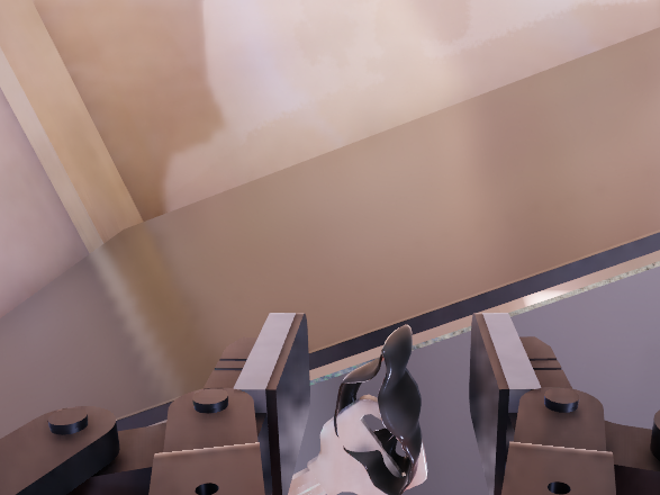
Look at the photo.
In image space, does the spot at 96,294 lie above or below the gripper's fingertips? Above
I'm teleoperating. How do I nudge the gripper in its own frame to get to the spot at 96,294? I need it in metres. 0.175 metres to the left, 0.088 metres down, 0.302 metres forward
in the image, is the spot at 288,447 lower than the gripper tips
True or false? True
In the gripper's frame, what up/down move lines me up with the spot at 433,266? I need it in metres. 0.016 metres down
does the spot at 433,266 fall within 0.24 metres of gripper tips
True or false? True
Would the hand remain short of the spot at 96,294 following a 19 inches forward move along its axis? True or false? False
